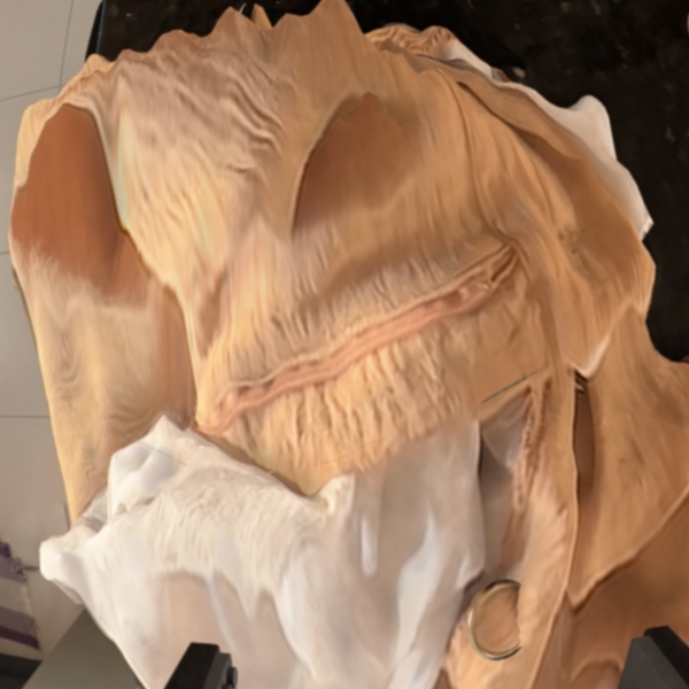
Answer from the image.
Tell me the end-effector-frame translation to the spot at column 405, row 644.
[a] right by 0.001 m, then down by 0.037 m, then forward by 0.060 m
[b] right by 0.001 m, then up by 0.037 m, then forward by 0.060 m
a
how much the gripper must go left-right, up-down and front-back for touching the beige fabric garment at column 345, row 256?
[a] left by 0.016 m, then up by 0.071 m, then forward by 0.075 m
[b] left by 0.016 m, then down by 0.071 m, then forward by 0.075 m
a
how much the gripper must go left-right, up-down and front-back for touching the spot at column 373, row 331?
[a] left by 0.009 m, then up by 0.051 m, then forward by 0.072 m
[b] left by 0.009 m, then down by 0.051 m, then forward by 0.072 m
a
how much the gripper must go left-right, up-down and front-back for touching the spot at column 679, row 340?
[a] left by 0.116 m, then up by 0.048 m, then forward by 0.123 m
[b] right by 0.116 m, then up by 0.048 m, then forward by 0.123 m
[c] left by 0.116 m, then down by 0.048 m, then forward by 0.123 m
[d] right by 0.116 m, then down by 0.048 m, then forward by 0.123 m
b
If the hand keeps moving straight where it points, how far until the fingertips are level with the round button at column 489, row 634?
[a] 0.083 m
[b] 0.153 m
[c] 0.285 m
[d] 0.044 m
d
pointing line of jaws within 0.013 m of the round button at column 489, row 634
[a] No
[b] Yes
a
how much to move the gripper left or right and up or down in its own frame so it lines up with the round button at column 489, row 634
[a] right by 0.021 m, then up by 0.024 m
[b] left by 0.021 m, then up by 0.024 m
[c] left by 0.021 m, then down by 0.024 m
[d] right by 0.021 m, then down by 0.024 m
d
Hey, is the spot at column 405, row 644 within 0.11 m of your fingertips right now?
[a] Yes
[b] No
a
